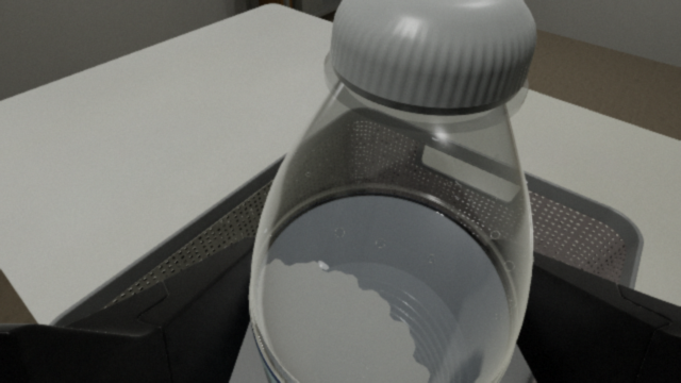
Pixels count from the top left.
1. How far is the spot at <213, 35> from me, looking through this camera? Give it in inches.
32.4 in
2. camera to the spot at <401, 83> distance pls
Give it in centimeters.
4.0 cm
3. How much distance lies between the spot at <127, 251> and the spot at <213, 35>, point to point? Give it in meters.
0.585 m
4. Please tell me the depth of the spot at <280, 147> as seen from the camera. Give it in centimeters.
55.0 cm
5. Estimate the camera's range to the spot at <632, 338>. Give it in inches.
2.4 in
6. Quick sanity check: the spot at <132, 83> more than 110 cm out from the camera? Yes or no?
No
